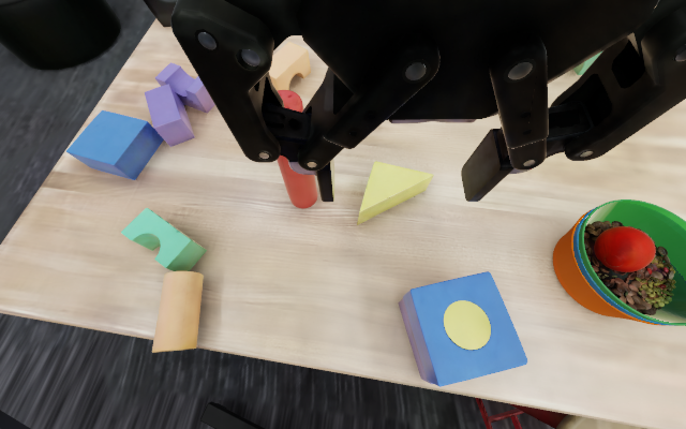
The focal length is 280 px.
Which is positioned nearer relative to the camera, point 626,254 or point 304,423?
point 626,254

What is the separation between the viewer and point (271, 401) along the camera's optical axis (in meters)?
1.106

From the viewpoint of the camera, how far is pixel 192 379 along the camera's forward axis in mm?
1143

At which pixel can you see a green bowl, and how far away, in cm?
[636, 216], 29.4 cm

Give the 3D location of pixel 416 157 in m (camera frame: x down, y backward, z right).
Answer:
(-0.081, -0.391, 0.103)

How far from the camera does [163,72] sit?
41.6 centimetres

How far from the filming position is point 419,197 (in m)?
0.364

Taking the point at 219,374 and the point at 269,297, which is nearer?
the point at 269,297

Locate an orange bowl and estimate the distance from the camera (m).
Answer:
(572, 283), 0.289 m

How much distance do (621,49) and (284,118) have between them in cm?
11.6

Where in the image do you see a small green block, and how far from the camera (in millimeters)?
[146, 222], 315 millimeters

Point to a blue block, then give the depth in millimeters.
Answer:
(115,156), 355 millimeters

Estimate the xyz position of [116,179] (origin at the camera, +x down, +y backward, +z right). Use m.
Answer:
(-0.049, -0.386, -0.316)

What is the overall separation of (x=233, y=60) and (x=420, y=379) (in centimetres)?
31.2

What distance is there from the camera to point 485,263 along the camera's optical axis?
0.326 meters

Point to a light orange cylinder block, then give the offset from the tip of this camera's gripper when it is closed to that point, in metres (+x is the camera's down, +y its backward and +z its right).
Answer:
(180,323), offset (0.119, -0.103, -0.191)

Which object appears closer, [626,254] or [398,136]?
[626,254]

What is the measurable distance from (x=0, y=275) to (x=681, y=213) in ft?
2.750

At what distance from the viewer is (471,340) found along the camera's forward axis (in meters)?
0.225

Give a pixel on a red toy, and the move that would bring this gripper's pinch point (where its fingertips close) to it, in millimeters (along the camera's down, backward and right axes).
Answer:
(611, 242), offset (40, -105, 233)

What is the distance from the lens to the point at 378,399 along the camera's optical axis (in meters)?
1.104

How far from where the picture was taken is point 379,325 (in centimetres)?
30.1

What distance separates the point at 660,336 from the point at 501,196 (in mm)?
209
